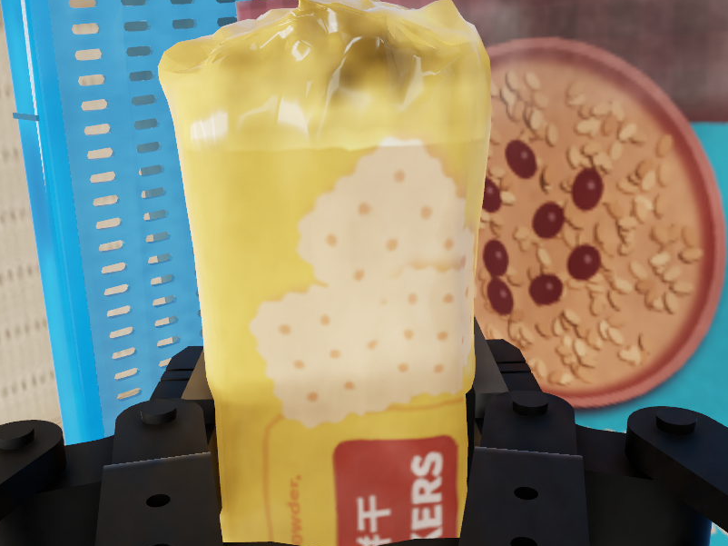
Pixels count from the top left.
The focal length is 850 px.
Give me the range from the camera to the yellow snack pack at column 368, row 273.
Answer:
About 11.5 centimetres
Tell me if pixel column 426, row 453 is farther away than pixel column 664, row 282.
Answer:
No
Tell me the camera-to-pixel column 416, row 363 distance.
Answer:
About 11.9 centimetres
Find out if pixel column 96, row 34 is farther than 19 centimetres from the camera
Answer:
Yes
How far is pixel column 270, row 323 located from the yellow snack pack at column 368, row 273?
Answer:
About 1.5 centimetres
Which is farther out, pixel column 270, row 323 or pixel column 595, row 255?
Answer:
Pixel column 595, row 255
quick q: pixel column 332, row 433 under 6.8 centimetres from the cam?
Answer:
No
